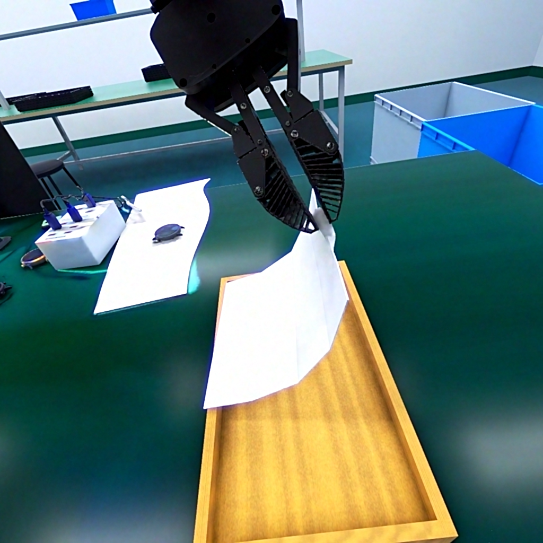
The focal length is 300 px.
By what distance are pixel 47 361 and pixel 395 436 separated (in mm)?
381

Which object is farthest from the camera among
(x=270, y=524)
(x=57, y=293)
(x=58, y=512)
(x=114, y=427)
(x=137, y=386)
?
(x=57, y=293)

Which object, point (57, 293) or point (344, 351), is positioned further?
point (57, 293)

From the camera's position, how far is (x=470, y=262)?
1.280 ft

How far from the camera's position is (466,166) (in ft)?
1.98

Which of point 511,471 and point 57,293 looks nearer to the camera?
point 511,471

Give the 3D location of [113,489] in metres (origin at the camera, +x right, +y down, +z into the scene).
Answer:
(-0.127, 0.175, 0.243)

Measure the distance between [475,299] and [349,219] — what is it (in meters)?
0.23

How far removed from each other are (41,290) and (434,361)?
1.789 feet

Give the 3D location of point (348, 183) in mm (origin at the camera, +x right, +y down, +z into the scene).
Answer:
(156, -178, 614)

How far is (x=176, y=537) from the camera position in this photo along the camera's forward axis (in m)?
0.21

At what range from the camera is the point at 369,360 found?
292 millimetres

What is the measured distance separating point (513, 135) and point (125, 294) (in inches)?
60.40

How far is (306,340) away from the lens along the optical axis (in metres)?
0.24

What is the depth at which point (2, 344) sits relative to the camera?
388mm

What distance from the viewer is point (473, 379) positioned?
27.3 centimetres

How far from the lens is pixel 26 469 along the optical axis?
10.40 inches
